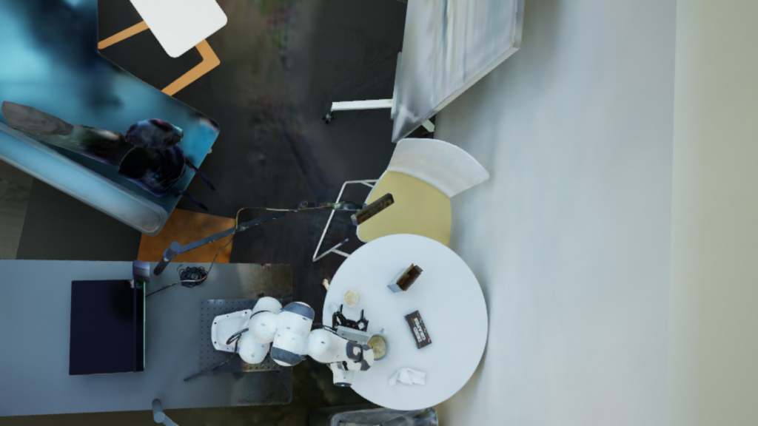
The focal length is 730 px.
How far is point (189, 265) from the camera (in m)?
3.090
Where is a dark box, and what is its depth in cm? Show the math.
Location: (414, 322)
Opposite edges: (410, 312), (424, 346)
Apparent span = √((424 - 410)² + (346 - 312)²) = 37 px
True span ≈ 15.5 cm
Depth = focal length × true span / apparent span = 730 × 15.5 / 37 = 305.8 cm
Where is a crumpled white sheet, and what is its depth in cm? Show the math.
Location: (403, 376)
Opposite edges: (390, 377), (425, 375)
Apparent span = √((425 - 390)² + (377 - 375)²) = 35 px
True span ≈ 15.0 cm
Depth = focal length × true span / apparent span = 730 × 15.0 / 35 = 312.9 cm
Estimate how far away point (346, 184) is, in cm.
430.6
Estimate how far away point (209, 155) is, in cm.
409.1
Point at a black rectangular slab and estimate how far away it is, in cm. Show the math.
Location: (100, 307)
Opposite edges: (106, 279), (106, 373)
Apparent span = 373 - 279 = 94 px
True span ≈ 36.3 cm
Depth = focal length × true span / apparent span = 730 × 36.3 / 94 = 281.9 cm
